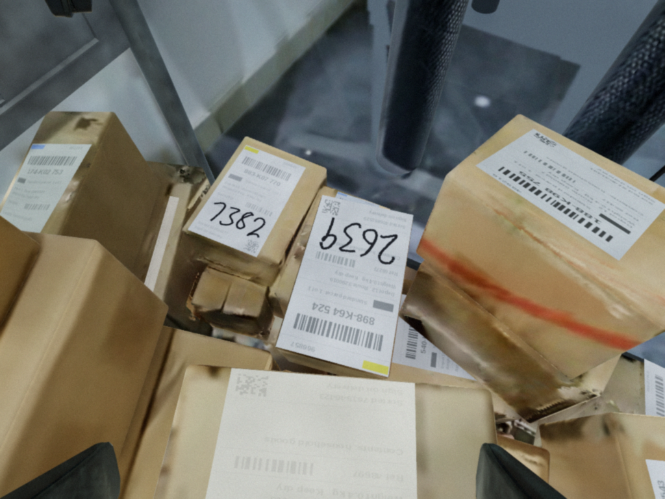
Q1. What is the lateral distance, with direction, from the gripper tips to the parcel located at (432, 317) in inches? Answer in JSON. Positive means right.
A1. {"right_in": 4.0}

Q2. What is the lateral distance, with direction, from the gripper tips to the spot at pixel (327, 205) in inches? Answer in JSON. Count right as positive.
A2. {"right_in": 0.2}

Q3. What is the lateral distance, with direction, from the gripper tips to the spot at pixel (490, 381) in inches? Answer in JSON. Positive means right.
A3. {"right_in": 6.1}

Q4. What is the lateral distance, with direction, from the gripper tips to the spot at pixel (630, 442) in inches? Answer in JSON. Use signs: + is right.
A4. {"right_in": 6.7}

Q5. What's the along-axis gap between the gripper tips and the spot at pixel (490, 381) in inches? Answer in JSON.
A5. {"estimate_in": 9.2}

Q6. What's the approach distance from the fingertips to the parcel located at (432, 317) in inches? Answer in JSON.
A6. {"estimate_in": 10.0}

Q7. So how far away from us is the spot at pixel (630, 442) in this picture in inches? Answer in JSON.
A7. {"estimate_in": 8.2}

